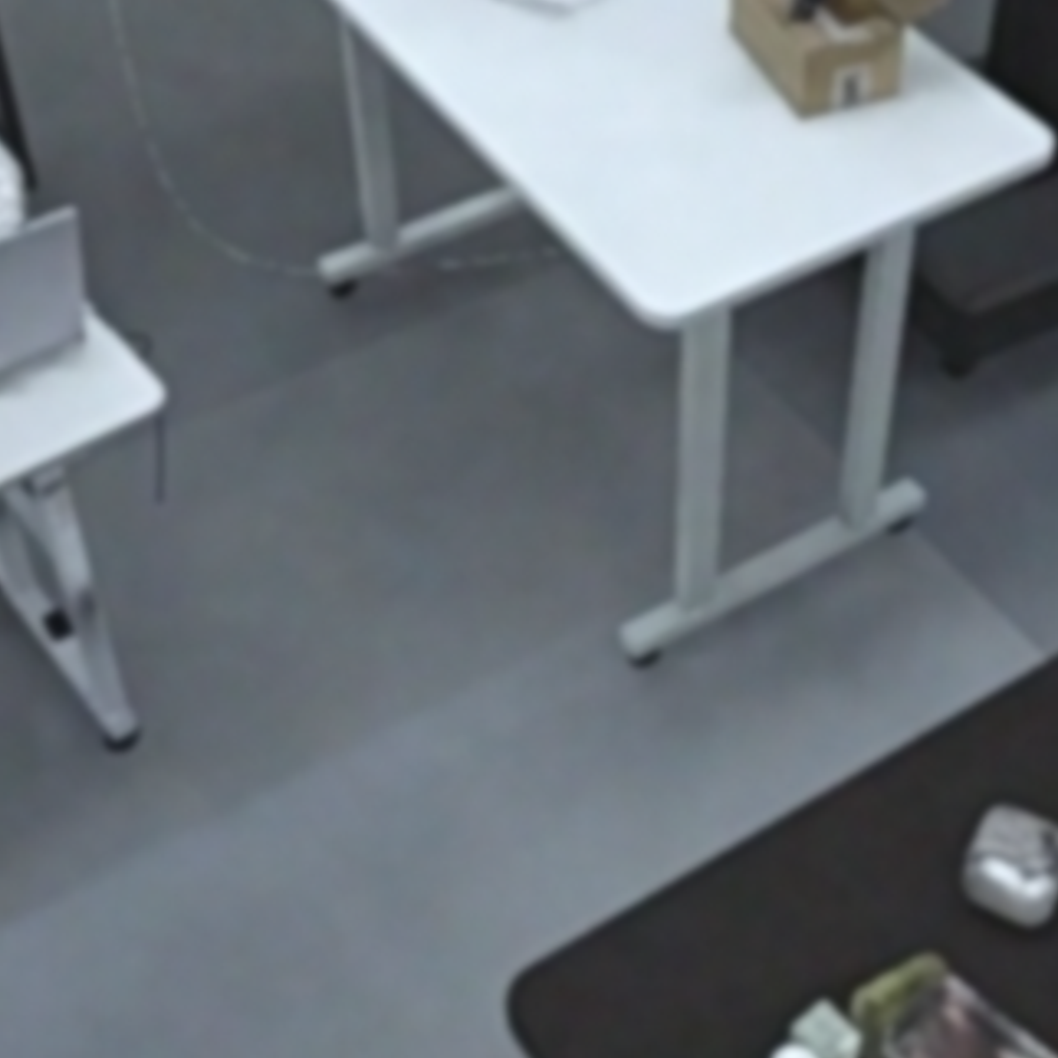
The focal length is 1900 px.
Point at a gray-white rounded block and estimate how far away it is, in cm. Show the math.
Pixel: (1026, 882)
Edge pixels: (995, 912), (1037, 818)
Span in the image = √((1037 − 995)² + (912 − 818)²) = 103 px
True span ≈ 8.7 cm
Distance = focal length × true span / span in the image = 1900 × 8.7 / 103 = 160.5 cm
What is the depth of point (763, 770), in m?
2.591
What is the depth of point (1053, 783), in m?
1.721
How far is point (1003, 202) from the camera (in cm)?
312.1
